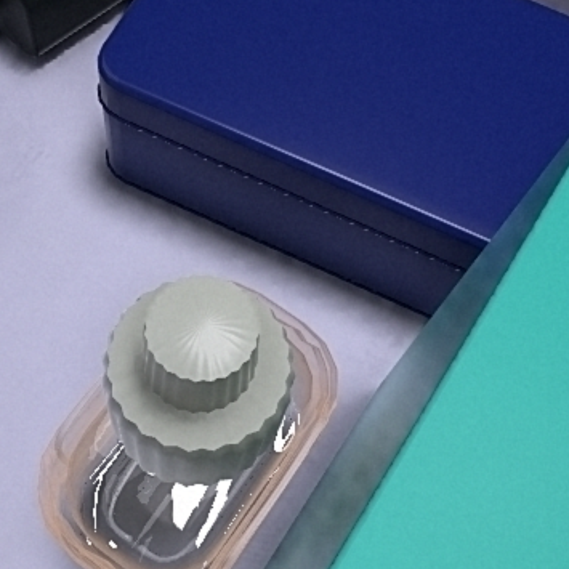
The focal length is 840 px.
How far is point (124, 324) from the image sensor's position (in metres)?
0.09

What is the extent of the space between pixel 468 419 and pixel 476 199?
0.281 ft

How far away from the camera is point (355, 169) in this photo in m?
0.13

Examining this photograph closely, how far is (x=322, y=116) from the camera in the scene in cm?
13.6

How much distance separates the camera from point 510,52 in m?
0.15

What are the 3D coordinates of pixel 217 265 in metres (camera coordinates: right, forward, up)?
(-0.013, 0.157, 0.004)

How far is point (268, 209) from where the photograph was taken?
0.15 m

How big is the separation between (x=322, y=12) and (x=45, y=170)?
6.0cm

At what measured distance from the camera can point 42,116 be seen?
16.5 centimetres

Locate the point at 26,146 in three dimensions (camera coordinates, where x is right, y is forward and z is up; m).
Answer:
(-0.050, 0.162, 0.027)

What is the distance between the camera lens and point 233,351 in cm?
7.9

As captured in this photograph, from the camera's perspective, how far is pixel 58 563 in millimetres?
132

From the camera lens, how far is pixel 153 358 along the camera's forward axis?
0.08 meters

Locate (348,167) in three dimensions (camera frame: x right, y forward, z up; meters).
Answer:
(0.010, 0.132, 0.018)
